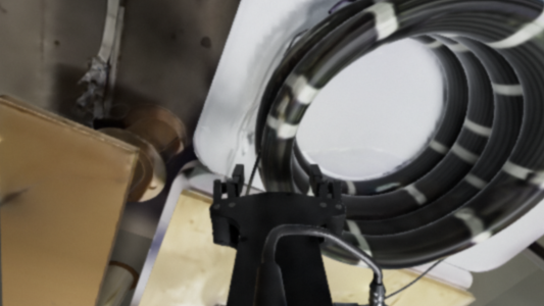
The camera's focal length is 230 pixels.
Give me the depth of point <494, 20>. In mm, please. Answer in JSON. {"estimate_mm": 157}
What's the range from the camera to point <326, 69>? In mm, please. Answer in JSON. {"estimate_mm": 170}
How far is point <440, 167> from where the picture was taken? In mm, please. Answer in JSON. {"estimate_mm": 341}
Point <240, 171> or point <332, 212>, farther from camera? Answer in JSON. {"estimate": "point <240, 171>"}
